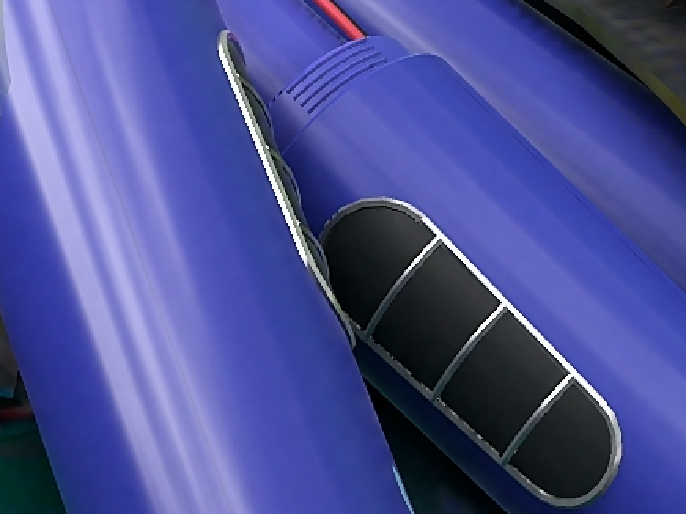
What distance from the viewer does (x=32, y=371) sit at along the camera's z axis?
0.228 m

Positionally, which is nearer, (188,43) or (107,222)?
(107,222)

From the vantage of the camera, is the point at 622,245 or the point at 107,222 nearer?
the point at 107,222

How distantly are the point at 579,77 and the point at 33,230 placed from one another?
0.338 feet

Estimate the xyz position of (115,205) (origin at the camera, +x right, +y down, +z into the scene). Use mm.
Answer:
(-26, -6, 227)

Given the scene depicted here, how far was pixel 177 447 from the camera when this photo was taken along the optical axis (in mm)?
207

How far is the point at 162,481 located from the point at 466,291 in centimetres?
6.6

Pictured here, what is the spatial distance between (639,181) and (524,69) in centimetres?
2.6

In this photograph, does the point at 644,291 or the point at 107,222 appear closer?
the point at 107,222

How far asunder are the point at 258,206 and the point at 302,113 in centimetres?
4.3

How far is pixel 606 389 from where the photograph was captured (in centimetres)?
25.3

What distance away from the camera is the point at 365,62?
277 mm

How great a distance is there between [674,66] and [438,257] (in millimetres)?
50

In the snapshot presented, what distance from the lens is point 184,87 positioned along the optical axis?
241 millimetres

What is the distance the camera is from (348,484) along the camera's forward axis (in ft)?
0.676

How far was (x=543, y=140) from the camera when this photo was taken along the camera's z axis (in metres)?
0.296

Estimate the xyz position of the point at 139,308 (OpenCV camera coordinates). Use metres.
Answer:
(-0.022, 0.006, 0.218)

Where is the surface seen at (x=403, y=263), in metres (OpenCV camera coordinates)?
(0.008, 0.001, 0.262)

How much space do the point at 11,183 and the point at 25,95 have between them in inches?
0.46

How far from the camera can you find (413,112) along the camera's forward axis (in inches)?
10.63

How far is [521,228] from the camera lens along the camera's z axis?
262 mm
